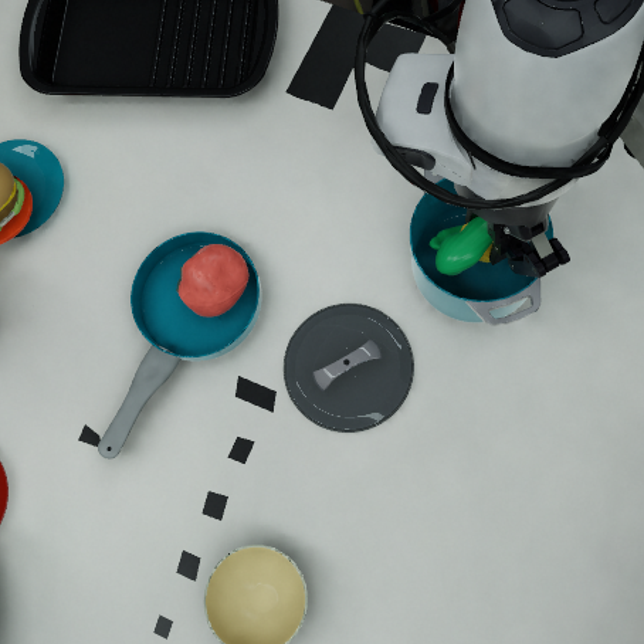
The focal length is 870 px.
The physical width of the lid at (373, 372) comes out to 11 centimeters.
The straight-line distance between the pale hemisphere at (274, 595) and the black baking tray at (168, 29) is 54 centimeters.
Between the pale hemisphere at (274, 595) and the black baking tray at (168, 29), the lens is nearest to the pale hemisphere.
